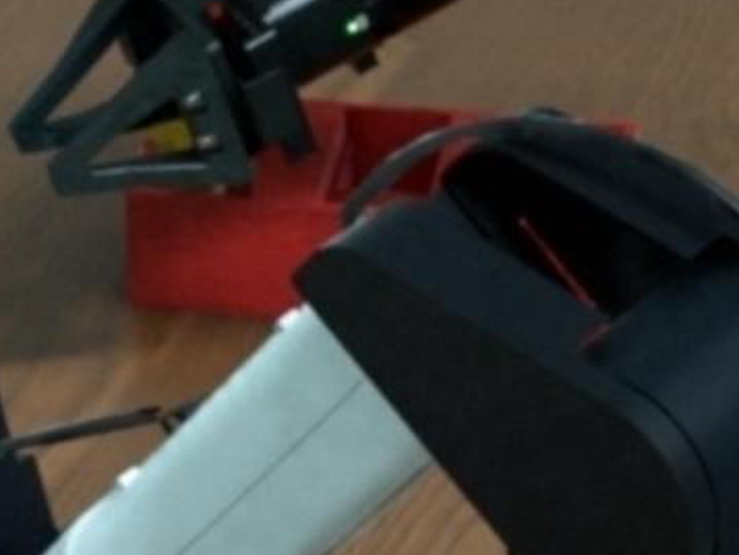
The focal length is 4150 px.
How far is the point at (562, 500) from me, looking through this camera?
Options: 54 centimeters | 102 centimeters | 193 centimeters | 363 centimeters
102 centimeters
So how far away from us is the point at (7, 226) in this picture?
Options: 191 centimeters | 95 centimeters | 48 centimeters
191 centimeters
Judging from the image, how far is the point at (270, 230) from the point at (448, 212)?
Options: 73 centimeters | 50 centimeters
73 centimeters
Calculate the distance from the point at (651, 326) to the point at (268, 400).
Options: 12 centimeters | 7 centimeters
12 centimeters
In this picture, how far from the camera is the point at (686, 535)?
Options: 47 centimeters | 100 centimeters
100 centimeters
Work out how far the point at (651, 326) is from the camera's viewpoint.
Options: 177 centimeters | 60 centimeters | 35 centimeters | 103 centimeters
103 centimeters
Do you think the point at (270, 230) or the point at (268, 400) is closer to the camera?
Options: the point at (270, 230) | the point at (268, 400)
the point at (268, 400)
